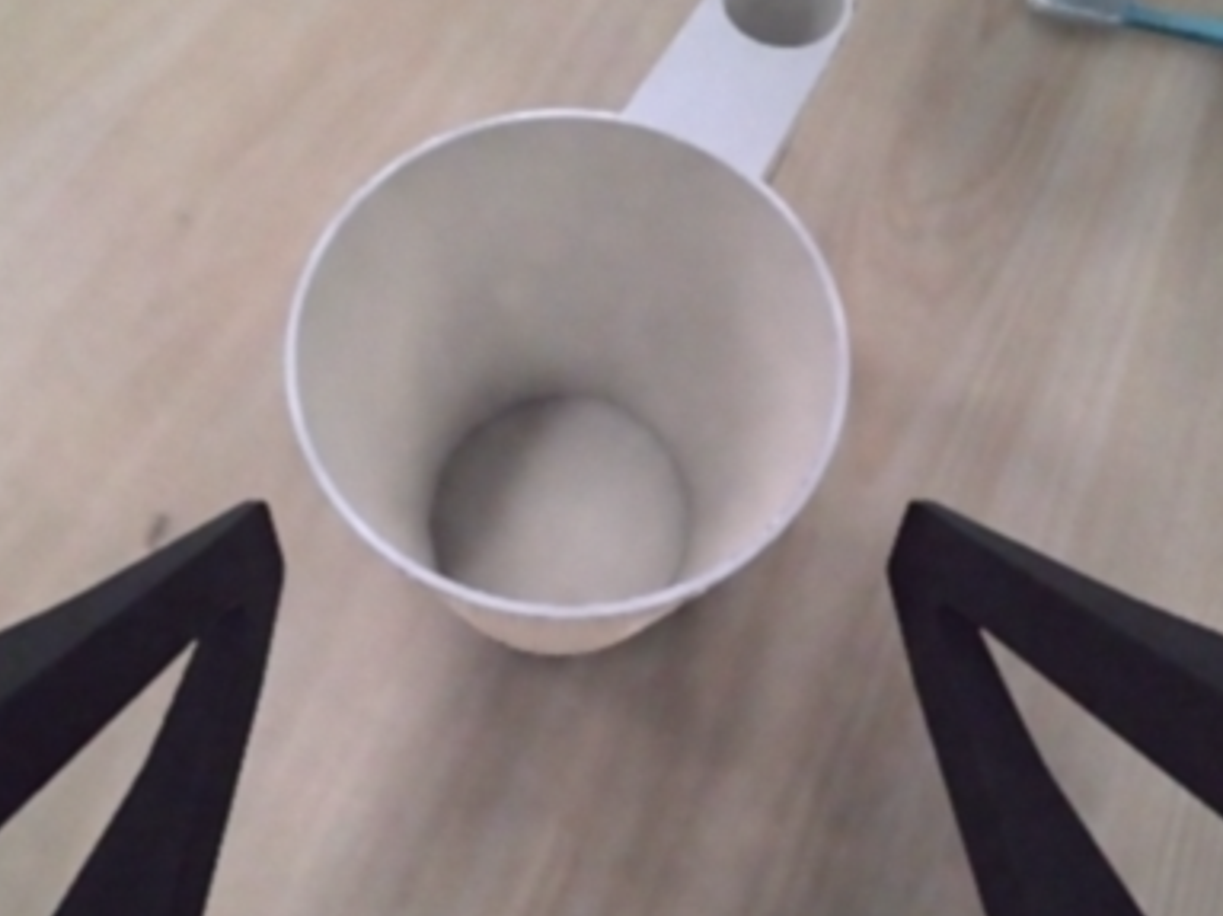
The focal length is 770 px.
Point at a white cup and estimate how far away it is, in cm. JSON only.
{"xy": [585, 422], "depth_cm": 19.9}
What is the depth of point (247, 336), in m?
0.209
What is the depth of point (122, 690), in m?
0.073
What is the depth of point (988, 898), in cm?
9.0
